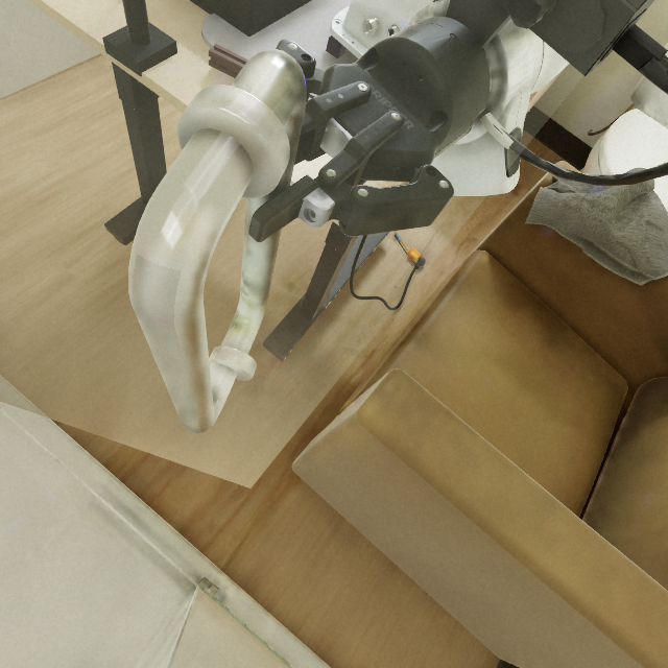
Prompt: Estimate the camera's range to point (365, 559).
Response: 117.4 centimetres

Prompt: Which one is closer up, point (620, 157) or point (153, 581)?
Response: Point (153, 581)

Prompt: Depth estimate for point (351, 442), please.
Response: 66.2 centimetres

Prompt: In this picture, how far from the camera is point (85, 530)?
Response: 102.9 centimetres

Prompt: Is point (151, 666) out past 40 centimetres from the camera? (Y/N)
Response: Y

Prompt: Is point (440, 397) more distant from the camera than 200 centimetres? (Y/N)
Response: N

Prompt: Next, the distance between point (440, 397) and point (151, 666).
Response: 88.1 centimetres

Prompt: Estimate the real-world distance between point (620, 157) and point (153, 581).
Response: 184.8 centimetres

